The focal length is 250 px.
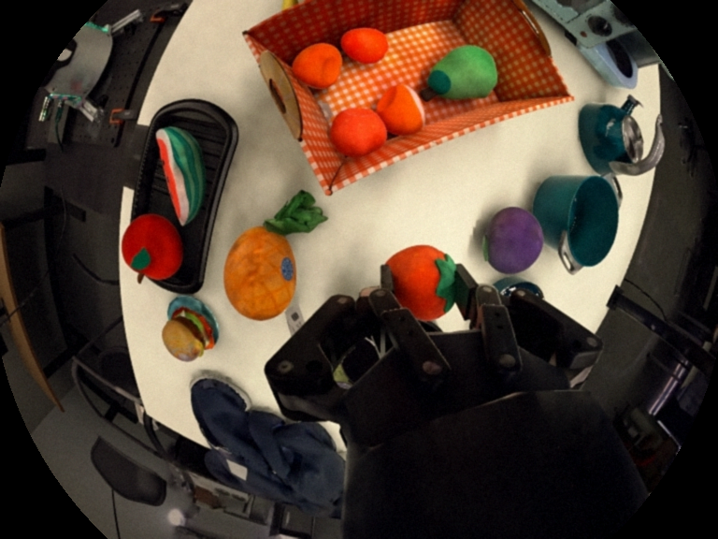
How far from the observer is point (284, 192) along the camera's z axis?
11.00 inches

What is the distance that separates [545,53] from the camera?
13.5cm

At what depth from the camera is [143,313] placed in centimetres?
33.6

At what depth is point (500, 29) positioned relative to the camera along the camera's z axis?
0.15 meters

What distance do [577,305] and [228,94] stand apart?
63.1 cm

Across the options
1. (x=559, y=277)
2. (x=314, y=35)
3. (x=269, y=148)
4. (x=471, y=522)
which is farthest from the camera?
(x=559, y=277)

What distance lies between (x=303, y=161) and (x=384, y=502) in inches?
11.67

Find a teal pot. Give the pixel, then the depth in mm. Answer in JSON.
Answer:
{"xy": [578, 229], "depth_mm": 280}

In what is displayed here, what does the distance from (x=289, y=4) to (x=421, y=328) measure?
0.36 m

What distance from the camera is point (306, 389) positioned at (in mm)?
76

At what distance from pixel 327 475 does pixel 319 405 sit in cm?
45.4

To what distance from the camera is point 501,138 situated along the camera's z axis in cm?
25.4

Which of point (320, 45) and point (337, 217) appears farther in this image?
point (337, 217)

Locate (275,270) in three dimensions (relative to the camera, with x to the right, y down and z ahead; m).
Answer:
(-0.081, 0.001, 0.235)

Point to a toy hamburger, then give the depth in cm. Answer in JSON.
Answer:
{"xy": [182, 339], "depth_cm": 27.4}

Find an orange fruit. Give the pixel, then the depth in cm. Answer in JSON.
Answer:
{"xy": [265, 248], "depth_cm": 23.5}

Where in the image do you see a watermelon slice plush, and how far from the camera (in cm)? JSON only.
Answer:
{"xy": [184, 157], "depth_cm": 21.8}

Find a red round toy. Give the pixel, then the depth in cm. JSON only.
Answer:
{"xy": [155, 250], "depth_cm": 22.7}

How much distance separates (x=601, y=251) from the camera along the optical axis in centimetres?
22.8

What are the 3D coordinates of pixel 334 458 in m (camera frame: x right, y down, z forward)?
(-0.048, 0.364, 0.392)

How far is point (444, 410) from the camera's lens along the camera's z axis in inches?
2.43

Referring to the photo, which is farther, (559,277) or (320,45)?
(559,277)
